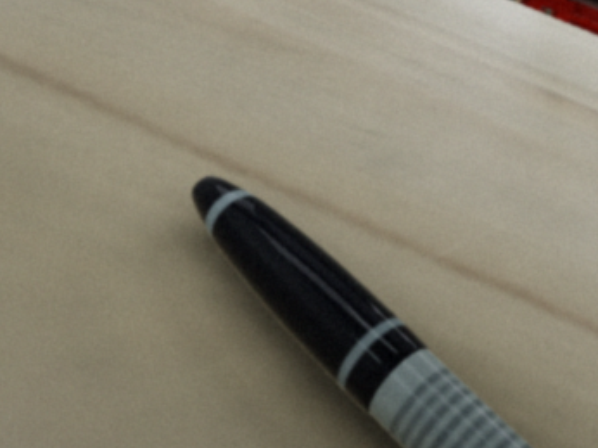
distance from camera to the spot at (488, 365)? 10.6 cm
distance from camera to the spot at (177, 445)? 7.9 cm
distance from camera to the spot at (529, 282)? 13.3 cm
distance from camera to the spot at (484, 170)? 17.9 cm
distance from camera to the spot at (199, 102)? 16.1 cm
